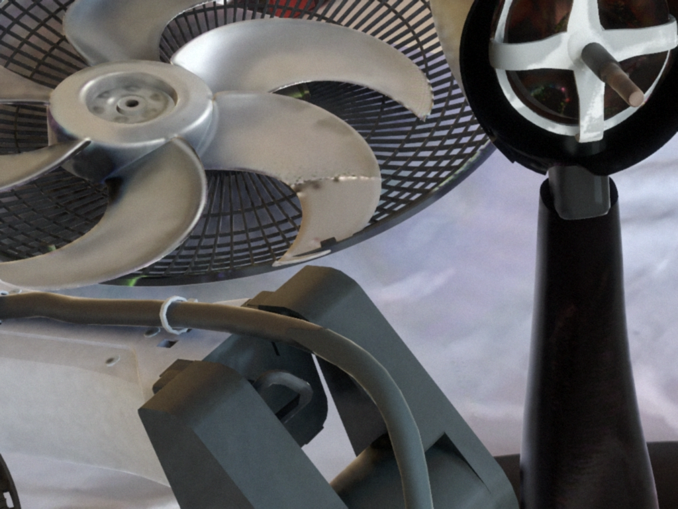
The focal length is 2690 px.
**Question:** Could you estimate how far the silver fan blades at (220, 107) is from the camera, in metres?
**Answer:** around 1.68 m

**Question:** Could you estimate how far pixel (612, 46) is from the camera, in metres?
**Answer:** around 1.13 m

**Question:** Could you estimate how far pixel (600, 254) is from the camera, in metres?
**Answer:** around 1.20 m

**Question:** Could you estimate how far pixel (277, 57) is from the camera, in metres?
**Answer:** around 1.75 m

